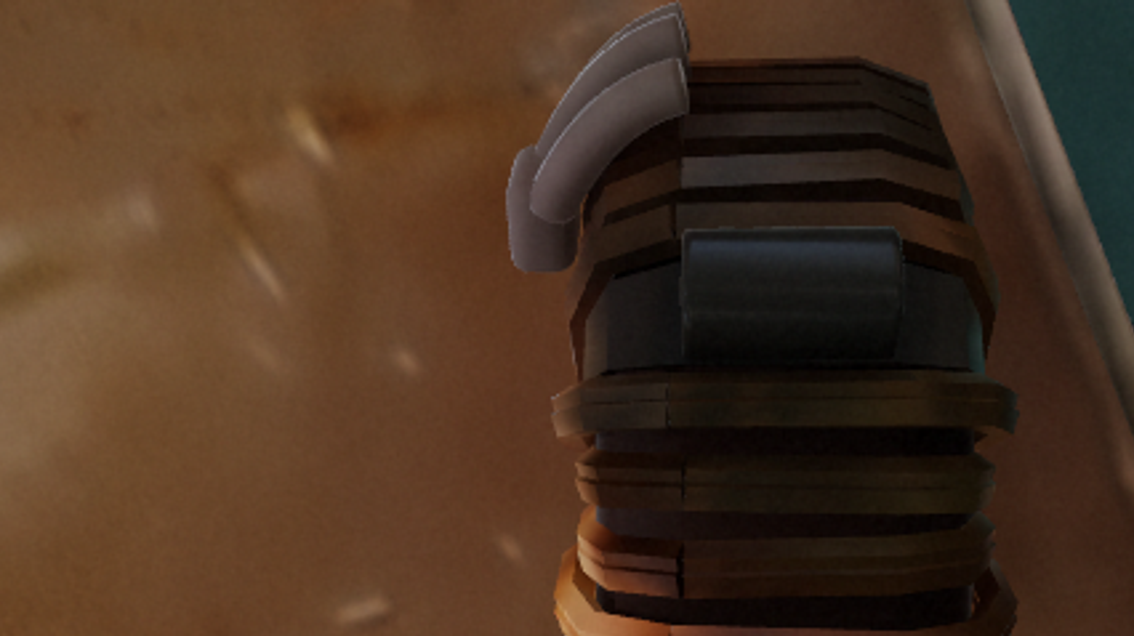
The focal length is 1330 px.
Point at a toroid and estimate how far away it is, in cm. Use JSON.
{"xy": [799, 469], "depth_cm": 12.8}
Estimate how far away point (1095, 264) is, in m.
0.232
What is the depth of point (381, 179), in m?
0.238
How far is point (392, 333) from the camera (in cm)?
24.5
